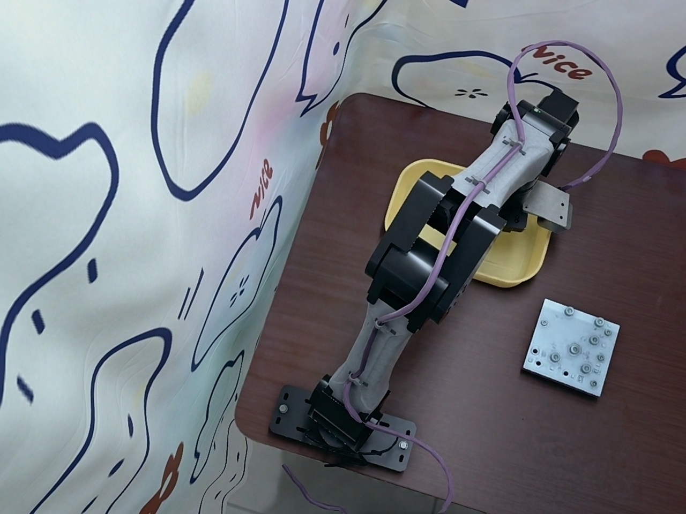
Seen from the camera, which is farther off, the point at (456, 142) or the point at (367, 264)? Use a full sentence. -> Out of the point at (456, 142) and the point at (367, 264), the one further from the camera is the point at (456, 142).
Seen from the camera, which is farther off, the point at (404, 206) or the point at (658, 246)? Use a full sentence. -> Out of the point at (404, 206) and the point at (658, 246), the one further from the camera is the point at (658, 246).
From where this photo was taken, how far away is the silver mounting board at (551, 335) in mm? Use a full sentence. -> Judging by eye, the silver mounting board at (551, 335) is 1014 mm from the camera.
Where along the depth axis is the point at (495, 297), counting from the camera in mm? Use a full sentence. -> The estimated depth of the point at (495, 297) from the camera is 1072 mm.
